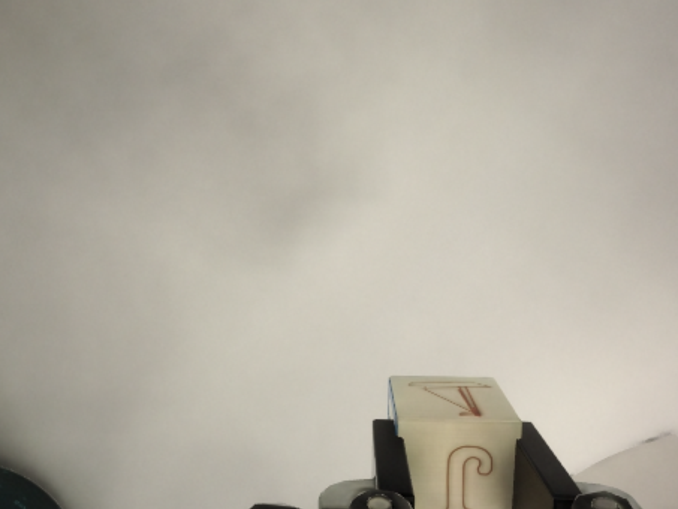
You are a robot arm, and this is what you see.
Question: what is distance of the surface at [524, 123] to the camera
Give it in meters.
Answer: The z-distance from the camera to the surface at [524, 123] is 0.259 m.

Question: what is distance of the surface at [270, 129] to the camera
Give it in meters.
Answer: The z-distance from the camera to the surface at [270, 129] is 0.259 m.

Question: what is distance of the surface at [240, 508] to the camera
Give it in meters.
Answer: The z-distance from the camera to the surface at [240, 508] is 0.291 m.

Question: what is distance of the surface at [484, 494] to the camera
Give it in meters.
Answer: The z-distance from the camera to the surface at [484, 494] is 0.155 m.

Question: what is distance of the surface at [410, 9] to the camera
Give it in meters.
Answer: The z-distance from the camera to the surface at [410, 9] is 0.251 m.

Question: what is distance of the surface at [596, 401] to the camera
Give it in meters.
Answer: The z-distance from the camera to the surface at [596, 401] is 0.282 m.

